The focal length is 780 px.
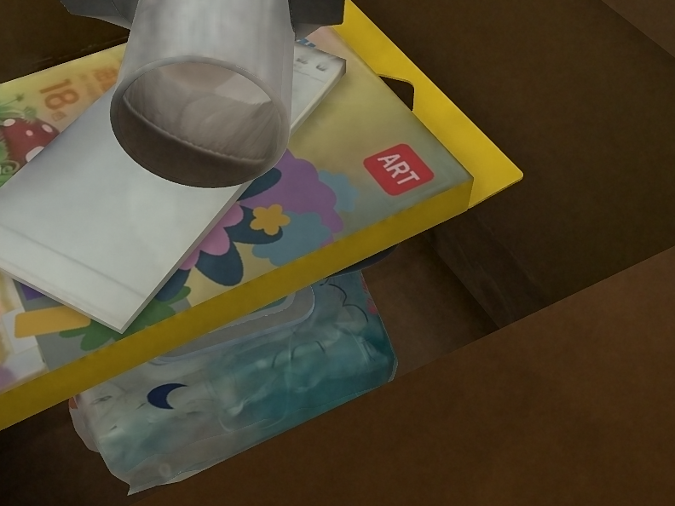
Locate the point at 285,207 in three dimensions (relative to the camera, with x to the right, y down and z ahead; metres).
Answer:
(-0.017, -0.015, 0.253)

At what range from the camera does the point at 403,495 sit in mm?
118

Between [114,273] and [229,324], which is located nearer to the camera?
[114,273]

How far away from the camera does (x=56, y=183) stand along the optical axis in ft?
0.83

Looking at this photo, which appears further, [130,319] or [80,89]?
[80,89]

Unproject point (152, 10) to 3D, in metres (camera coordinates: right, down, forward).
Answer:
(-0.043, -0.057, 0.182)

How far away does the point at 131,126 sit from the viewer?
19.0 centimetres

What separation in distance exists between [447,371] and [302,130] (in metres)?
0.15

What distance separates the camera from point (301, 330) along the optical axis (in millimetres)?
280

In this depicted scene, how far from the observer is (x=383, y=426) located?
136 millimetres

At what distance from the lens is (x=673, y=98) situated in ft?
0.75

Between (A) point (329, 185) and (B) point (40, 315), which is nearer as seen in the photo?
(B) point (40, 315)

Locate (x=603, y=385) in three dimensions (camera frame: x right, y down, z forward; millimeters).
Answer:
(45, 22, 132)

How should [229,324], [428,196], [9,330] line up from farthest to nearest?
[229,324] → [428,196] → [9,330]

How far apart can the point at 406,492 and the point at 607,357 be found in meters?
0.05

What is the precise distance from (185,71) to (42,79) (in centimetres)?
9.8

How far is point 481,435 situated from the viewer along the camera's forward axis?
0.13m

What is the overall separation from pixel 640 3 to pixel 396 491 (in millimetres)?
168

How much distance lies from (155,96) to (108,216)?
55 millimetres

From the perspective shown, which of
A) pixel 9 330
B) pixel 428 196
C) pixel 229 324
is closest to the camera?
pixel 9 330

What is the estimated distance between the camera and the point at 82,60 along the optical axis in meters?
0.30

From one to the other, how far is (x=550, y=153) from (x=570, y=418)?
179mm

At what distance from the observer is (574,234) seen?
0.966ft
